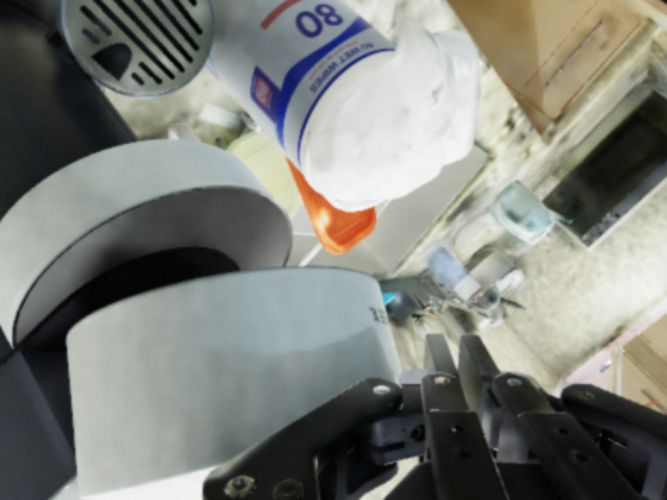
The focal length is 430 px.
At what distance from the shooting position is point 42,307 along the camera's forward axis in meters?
0.18

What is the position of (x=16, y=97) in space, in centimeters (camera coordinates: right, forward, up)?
(-15.5, 23.9, 7.3)

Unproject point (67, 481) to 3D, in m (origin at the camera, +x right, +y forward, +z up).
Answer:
(-0.097, 0.157, -0.086)

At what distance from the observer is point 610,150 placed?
1.32 meters

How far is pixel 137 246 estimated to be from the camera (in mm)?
185

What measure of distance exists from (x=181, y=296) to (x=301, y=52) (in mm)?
197

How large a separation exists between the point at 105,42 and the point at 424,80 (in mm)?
189

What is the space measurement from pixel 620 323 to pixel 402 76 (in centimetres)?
177.9

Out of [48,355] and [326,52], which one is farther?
[326,52]

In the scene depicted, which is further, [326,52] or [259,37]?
[259,37]

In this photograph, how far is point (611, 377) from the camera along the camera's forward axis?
3.438 feet

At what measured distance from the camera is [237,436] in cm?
12.7

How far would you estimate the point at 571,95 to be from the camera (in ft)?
3.99

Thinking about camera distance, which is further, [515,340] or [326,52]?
[515,340]

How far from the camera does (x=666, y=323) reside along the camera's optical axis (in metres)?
1.27

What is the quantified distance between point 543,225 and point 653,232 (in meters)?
0.71

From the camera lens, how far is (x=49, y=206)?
0.17 meters
